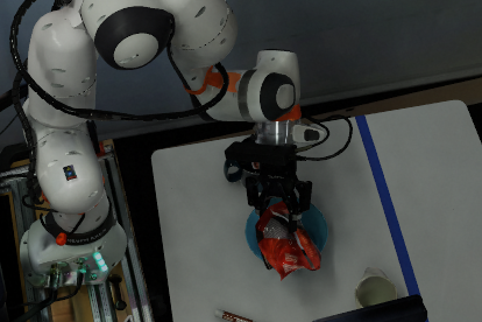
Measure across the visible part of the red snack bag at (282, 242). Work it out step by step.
True size ≈ 12.9 cm
Opposite edges: (264, 213), (299, 269)
Size in the image = √((299 - 264)² + (269 - 213)²) = 66 px
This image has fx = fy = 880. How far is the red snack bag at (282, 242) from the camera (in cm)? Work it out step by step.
Distance from the camera = focal length · true size / size in the image = 880 · 12.9 / 66 = 172.0 cm
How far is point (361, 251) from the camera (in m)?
1.90
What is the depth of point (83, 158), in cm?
149.0
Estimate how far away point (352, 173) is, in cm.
201.7
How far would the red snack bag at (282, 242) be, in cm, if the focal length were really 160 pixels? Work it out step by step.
Distance from the camera = focal length · true size / size in the image = 160 · 12.9 / 66 = 31.3 cm
